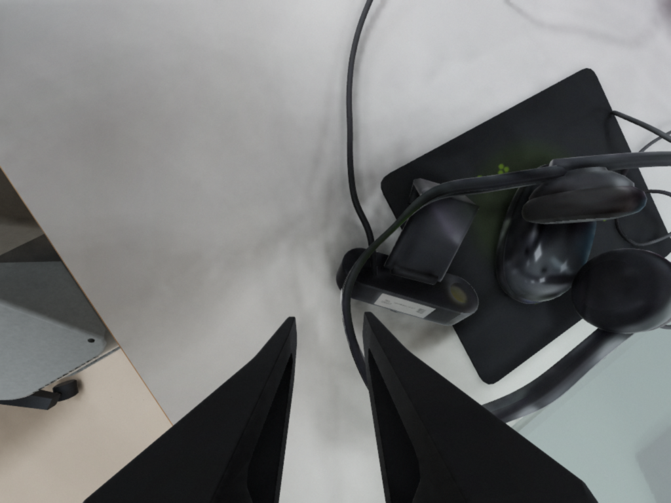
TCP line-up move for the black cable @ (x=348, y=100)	right: 15 mm, up: 92 mm
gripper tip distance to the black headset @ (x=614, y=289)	165 mm
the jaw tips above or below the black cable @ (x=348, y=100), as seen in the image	below
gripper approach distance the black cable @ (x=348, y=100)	110 mm
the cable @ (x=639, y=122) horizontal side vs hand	right
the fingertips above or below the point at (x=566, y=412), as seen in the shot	above
